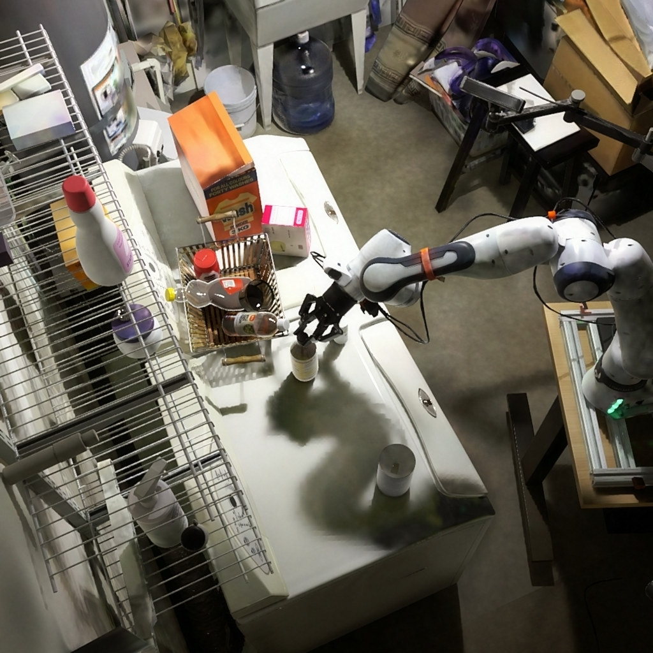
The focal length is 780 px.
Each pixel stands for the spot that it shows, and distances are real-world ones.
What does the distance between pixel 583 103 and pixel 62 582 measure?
8.375 ft

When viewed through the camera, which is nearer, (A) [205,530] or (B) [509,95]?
(A) [205,530]

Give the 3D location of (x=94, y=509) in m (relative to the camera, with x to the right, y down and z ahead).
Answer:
(-0.475, 0.375, 1.598)

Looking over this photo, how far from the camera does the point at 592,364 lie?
7.293 ft

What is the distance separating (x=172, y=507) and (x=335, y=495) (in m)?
0.600

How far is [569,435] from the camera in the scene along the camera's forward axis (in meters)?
2.120

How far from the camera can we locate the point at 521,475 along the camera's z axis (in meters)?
2.730

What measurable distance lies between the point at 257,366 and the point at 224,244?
35.2cm

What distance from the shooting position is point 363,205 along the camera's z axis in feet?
11.472

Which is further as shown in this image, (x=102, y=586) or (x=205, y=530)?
(x=102, y=586)

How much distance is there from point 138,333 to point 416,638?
1728 millimetres

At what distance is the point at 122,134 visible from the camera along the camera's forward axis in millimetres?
2502

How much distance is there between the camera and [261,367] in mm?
2088

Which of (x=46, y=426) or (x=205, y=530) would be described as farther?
(x=46, y=426)

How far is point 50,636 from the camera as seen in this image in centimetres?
109.9

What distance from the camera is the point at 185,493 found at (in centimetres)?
281.7

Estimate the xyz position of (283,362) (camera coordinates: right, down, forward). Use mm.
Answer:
(-115, 97, 2094)
